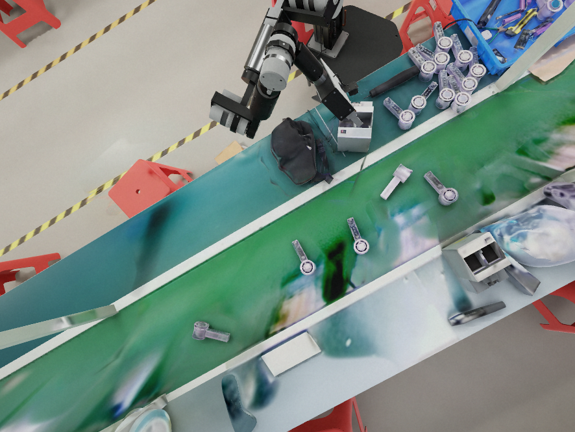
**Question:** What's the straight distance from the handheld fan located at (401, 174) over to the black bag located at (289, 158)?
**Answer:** approximately 17.5 inches

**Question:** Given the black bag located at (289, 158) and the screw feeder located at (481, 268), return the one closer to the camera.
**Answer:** the screw feeder

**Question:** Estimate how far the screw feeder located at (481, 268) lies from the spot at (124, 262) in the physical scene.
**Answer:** approximately 56.1 inches

